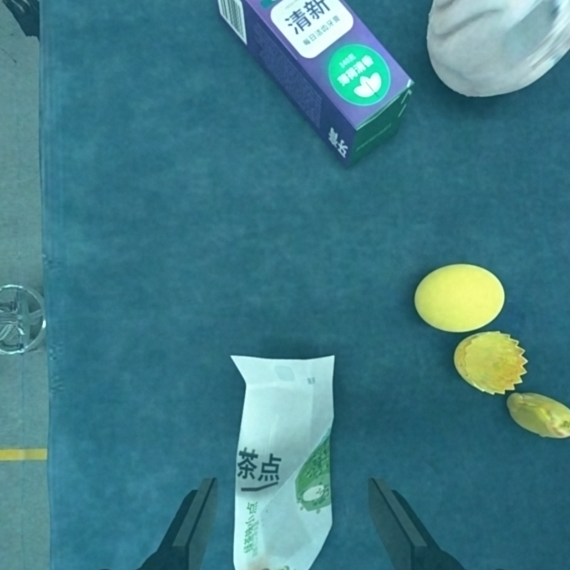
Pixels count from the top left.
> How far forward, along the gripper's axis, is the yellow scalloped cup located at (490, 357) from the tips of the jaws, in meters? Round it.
0.05 meters
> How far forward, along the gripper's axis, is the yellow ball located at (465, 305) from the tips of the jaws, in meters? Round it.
0.01 meters
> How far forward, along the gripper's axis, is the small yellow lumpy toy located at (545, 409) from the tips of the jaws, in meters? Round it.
0.03 meters
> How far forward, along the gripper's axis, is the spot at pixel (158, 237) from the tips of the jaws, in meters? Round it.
0.06 meters
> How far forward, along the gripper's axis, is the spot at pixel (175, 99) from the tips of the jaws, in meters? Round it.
0.06 meters
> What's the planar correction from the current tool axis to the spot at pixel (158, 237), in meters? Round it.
Left by 0.12 meters and up by 0.17 meters
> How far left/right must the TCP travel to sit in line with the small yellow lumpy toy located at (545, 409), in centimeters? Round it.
Right by 19 centimeters
